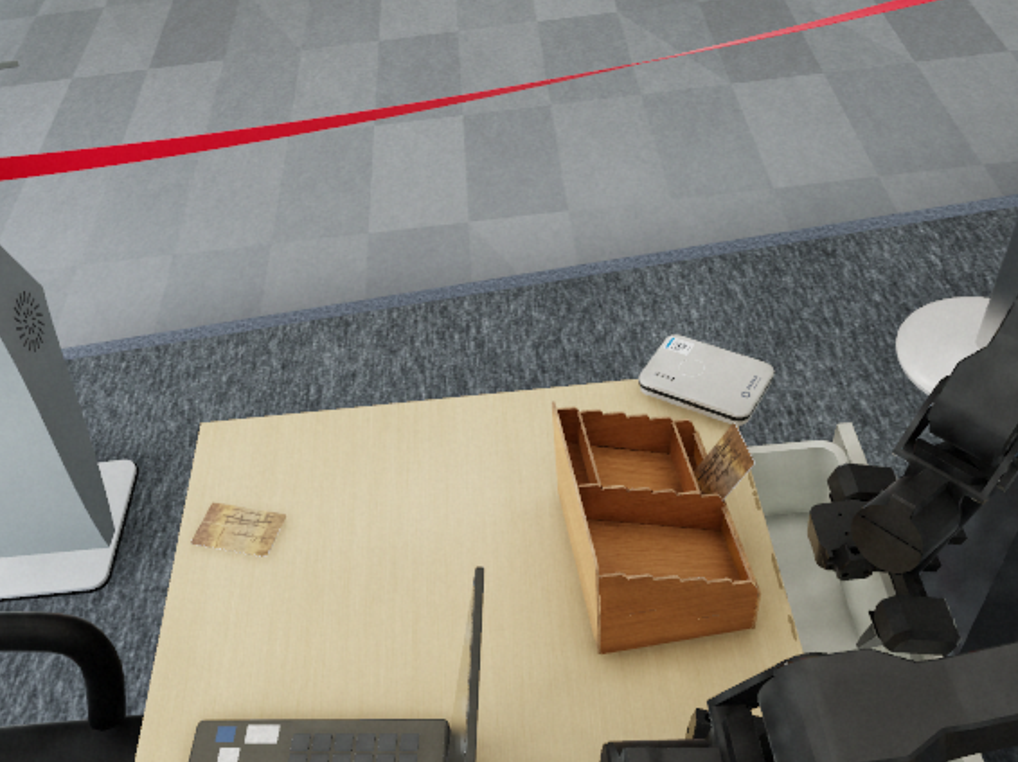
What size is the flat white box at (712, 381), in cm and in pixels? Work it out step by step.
Actual size ≈ 12.4 cm
Endpoints: (651, 360), (762, 398)
Apparent size = √((762 − 651)² + (398 − 360)²) = 117 px
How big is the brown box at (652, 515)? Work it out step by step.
Actual size ≈ 21.2 cm
Endpoints: (627, 415), (683, 639)
Apparent size = √((683 − 627)² + (639 − 415)²) = 231 px
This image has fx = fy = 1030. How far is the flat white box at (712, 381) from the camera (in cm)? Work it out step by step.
Depth = focal length × actual size / apparent size = 1030 × 12.4 / 117 = 109.2 cm
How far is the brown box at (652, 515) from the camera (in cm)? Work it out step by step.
Depth = focal length × actual size / apparent size = 1030 × 21.2 / 231 = 94.5 cm
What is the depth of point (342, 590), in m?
0.98
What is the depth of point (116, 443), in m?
2.16
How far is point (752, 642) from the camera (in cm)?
89.3
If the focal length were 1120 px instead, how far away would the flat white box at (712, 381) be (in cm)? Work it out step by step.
Depth = focal length × actual size / apparent size = 1120 × 12.4 / 117 = 118.7 cm
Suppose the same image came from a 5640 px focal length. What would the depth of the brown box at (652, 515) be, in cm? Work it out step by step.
Depth = focal length × actual size / apparent size = 5640 × 21.2 / 231 = 517.6 cm
